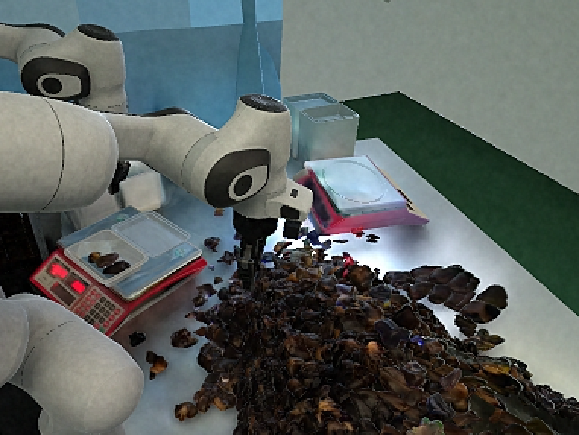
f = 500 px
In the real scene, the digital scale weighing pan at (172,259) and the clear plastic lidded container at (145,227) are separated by 0.143m, point to point.
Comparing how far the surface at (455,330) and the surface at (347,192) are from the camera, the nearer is the surface at (455,330).
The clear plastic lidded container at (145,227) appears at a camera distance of 1.270m.
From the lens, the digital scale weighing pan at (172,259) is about 1.188m away.
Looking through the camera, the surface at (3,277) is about 1.274m away.
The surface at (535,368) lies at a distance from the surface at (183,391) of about 0.779m.
